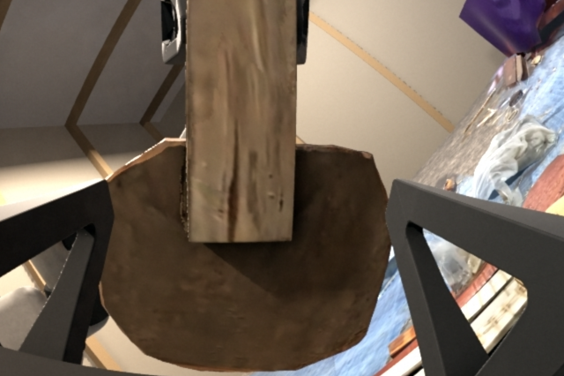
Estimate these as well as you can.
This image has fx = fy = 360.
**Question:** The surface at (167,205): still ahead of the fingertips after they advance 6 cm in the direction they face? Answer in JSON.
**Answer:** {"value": true}

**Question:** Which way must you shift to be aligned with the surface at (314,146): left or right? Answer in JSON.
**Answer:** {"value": "right"}

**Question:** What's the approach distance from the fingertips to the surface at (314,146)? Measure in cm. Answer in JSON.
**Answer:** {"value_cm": 9.7}

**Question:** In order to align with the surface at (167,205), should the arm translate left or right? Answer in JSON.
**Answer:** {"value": "left"}

